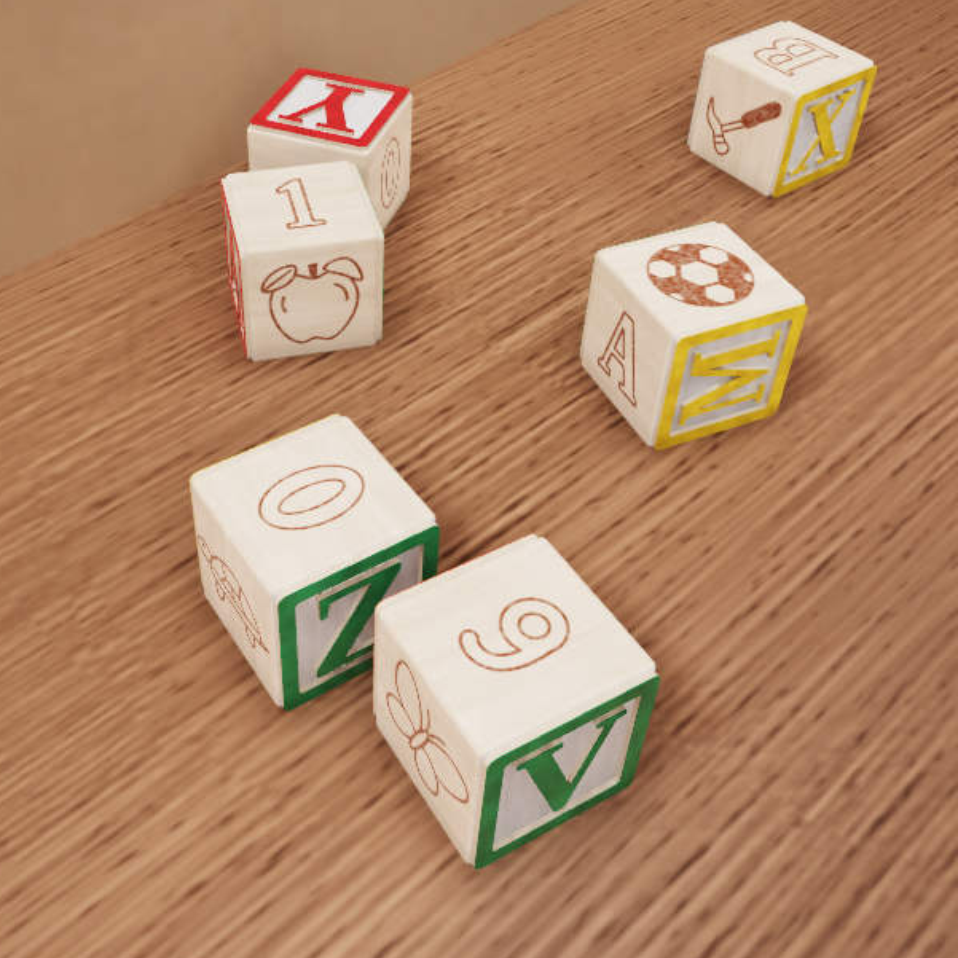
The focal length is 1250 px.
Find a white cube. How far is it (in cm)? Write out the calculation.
Pixel: (464, 662)
Edges: (447, 570), (581, 812)
Span in the image = √((581 - 447)² + (812 - 570)²) = 277 px
Actual span ≈ 4.1 cm
Depth = focal length · actual span / span in the image = 1250 · 4.1 / 277 = 18.5 cm
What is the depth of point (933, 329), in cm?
27.4
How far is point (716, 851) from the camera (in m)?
0.183
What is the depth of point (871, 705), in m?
0.202
